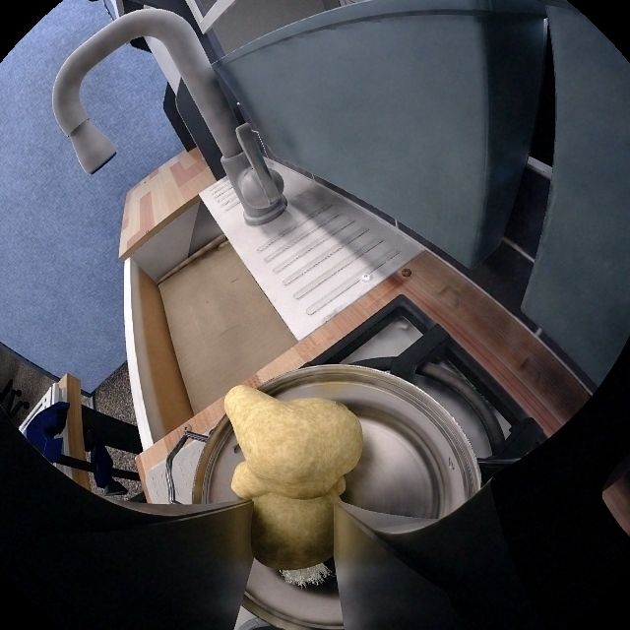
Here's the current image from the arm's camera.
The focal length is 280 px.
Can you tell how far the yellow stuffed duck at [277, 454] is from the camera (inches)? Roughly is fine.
3 inches.
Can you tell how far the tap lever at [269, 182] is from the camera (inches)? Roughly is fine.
8 inches.
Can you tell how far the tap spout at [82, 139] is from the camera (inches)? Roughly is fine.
6 inches.
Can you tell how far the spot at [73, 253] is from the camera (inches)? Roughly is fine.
24 inches.
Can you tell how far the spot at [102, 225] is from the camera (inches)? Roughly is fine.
24 inches.
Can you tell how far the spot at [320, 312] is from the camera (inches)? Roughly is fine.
7 inches.
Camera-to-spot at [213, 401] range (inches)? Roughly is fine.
11 inches.
